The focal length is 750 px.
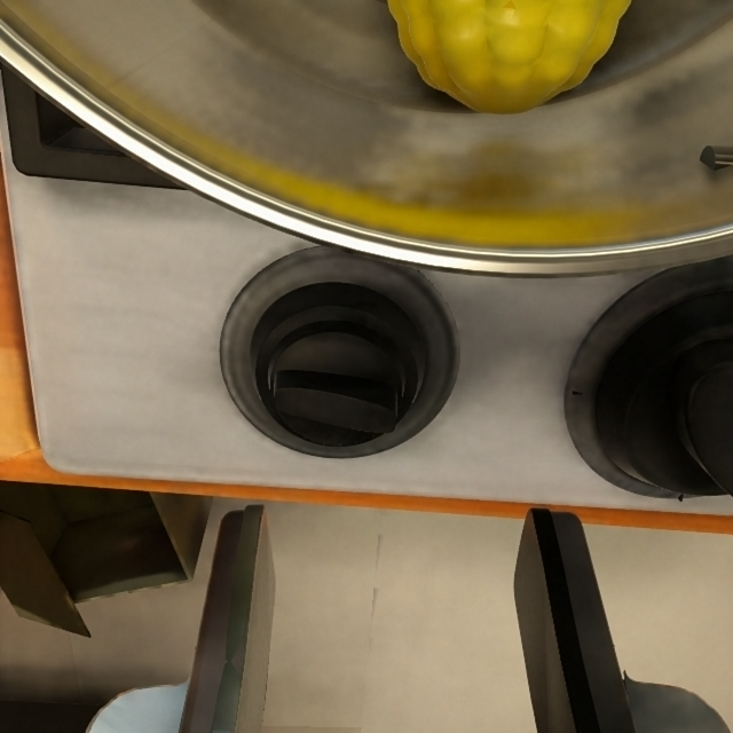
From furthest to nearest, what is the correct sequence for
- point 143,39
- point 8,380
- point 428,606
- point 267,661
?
point 428,606
point 8,380
point 267,661
point 143,39

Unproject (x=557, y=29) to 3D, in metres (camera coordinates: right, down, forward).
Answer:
(0.021, -0.037, 0.081)

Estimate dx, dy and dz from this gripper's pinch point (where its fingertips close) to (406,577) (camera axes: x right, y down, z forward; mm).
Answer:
(46, 244, 847)

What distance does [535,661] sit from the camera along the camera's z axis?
10.9cm

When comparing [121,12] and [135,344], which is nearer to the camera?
[121,12]

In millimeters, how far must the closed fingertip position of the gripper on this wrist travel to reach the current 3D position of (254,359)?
50

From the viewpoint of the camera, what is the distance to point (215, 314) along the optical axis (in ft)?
0.51

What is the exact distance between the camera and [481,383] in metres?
0.16

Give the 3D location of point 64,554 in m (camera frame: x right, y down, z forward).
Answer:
(-0.343, 0.214, 0.852)

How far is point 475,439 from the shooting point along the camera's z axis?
0.558ft

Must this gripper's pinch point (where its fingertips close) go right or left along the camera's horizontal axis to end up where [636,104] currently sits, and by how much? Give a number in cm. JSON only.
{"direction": "right", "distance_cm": 2.9}

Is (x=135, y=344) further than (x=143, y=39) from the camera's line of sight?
Yes

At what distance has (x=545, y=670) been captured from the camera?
103 mm

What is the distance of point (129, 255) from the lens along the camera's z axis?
0.15m

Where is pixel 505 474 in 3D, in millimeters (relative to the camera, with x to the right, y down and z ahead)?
(32, 25, 175)

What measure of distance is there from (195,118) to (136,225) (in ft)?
0.28

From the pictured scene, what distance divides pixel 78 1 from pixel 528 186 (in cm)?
4.5

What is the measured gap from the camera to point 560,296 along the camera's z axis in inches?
6.06

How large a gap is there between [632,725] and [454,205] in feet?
0.21

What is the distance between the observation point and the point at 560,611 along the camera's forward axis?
9.8cm

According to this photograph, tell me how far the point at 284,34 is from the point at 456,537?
0.88 m

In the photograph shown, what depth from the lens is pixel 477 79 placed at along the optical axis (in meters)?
0.09

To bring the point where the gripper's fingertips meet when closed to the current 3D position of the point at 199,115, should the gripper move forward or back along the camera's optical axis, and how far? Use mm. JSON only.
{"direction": "back", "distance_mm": 55}

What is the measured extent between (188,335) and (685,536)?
3.055ft

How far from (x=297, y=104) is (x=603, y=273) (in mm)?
43

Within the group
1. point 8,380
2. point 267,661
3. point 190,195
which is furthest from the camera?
point 8,380

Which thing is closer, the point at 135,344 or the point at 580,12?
the point at 580,12
